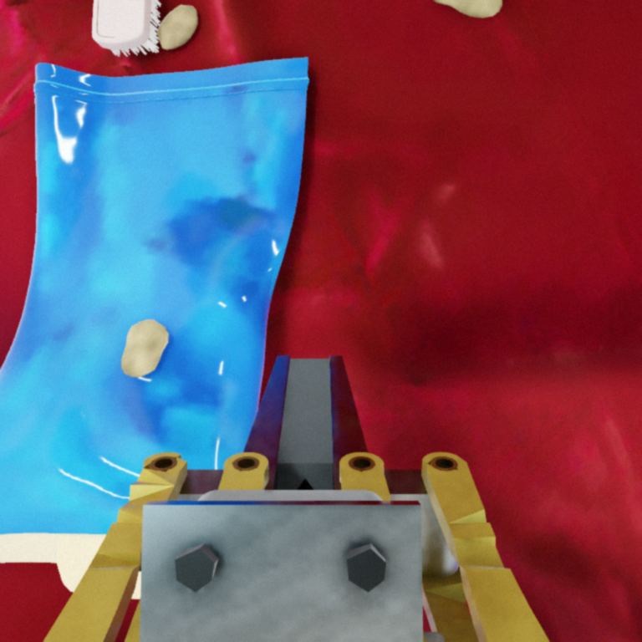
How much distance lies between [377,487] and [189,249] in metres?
0.213

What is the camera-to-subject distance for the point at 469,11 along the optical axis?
324 millimetres

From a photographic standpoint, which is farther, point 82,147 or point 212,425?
point 82,147

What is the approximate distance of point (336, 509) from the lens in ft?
0.197

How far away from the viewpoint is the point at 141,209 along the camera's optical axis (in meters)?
0.335

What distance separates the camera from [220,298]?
295mm

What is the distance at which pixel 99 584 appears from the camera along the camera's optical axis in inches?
4.03

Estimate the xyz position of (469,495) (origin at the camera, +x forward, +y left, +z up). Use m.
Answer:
(0.126, -0.030, -0.036)

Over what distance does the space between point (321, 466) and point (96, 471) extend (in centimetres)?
17.2

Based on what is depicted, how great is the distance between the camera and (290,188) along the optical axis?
12.81 inches

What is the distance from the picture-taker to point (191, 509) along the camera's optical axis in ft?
0.197

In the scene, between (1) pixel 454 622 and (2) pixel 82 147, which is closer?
(1) pixel 454 622

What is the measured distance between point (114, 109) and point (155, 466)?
0.935 feet

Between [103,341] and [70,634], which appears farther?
[103,341]

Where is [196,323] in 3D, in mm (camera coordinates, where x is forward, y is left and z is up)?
(289, 58, -1)

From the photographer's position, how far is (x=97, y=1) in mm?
360

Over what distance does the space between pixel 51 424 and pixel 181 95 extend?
19.4cm
